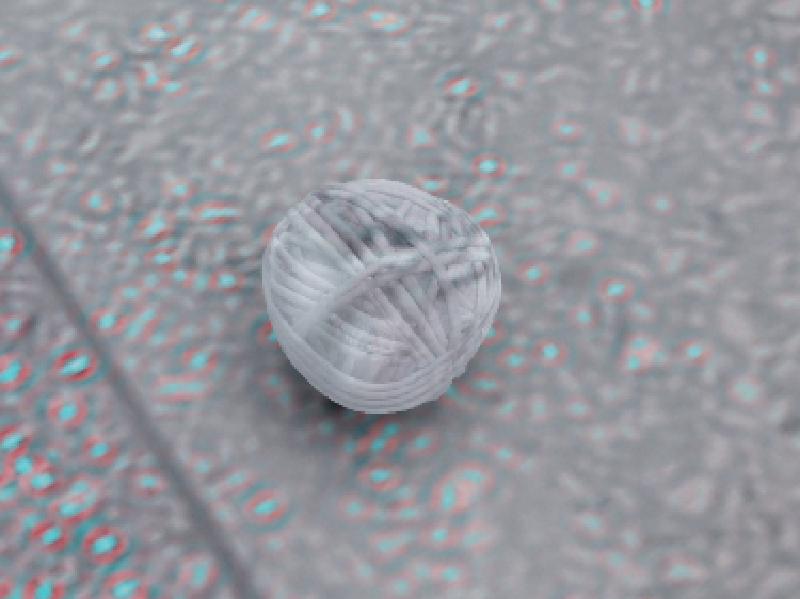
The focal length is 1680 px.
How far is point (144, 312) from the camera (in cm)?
58.7
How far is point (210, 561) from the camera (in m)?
0.532
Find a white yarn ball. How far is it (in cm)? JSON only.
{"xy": [374, 327], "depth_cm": 50.9}
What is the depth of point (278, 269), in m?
0.527
